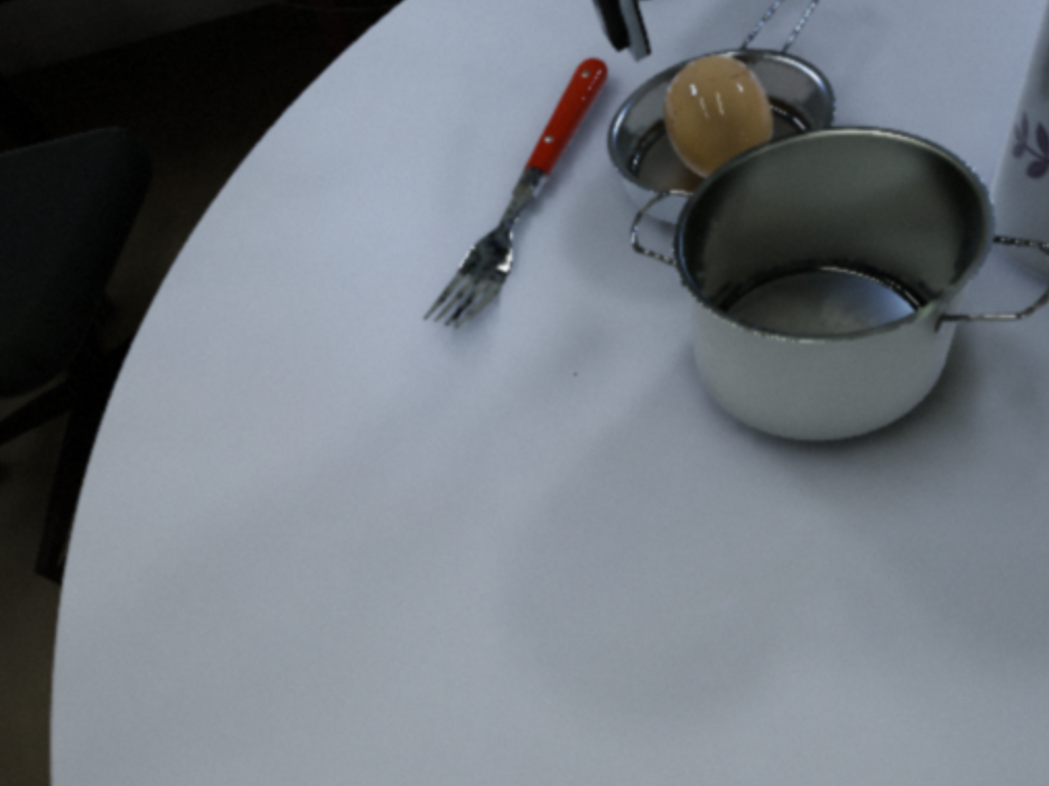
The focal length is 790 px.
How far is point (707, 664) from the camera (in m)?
0.268
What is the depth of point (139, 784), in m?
0.316
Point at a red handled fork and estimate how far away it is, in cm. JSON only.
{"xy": [546, 152], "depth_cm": 41.2}
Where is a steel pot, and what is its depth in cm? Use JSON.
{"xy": [819, 318], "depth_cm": 32.1}
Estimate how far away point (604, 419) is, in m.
0.331
